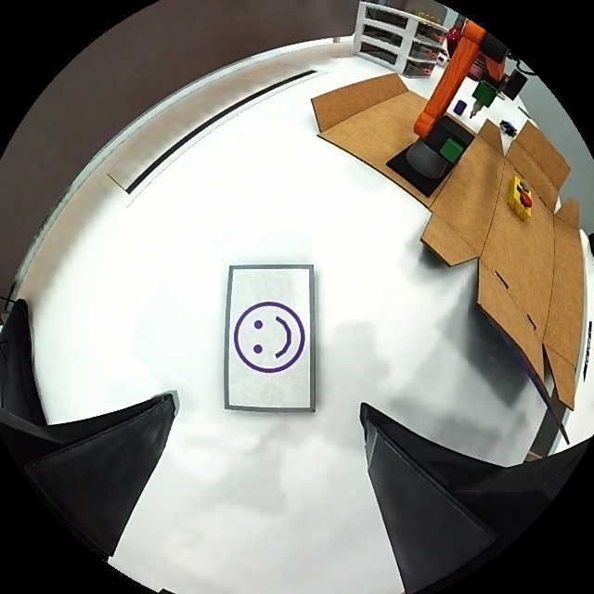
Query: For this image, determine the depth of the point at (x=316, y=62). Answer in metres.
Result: roughly 0.271 metres
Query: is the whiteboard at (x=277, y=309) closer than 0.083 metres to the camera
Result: no
